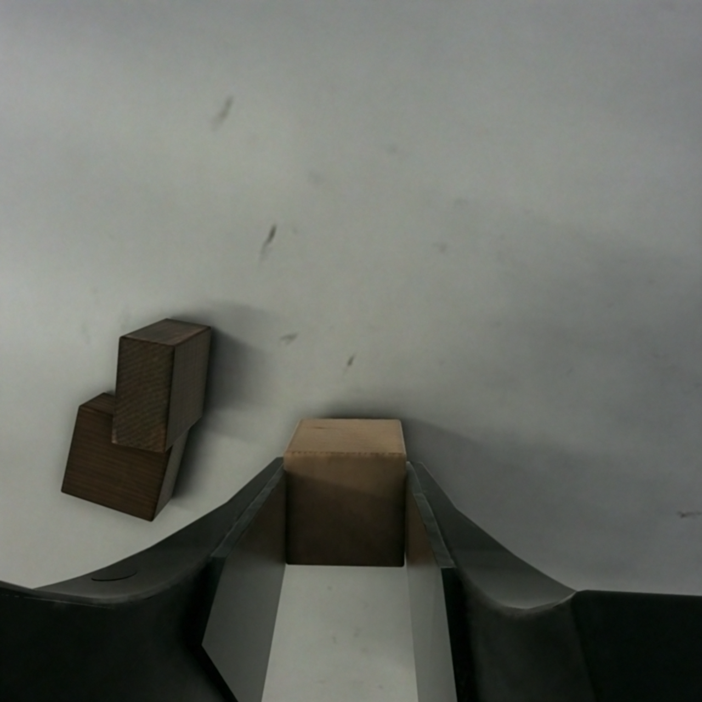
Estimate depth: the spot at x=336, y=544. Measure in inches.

5.4 inches, roughly.

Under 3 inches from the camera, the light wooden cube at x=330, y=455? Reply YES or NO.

NO.

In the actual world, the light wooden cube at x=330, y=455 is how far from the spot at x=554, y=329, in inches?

Around 3.1 inches.

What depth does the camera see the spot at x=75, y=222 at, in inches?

6.5 inches from the camera.

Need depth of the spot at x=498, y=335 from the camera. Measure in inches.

6.4 inches from the camera.

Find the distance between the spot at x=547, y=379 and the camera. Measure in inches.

Somewhere near 6.5 inches.

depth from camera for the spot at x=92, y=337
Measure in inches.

About 6.8 inches from the camera.

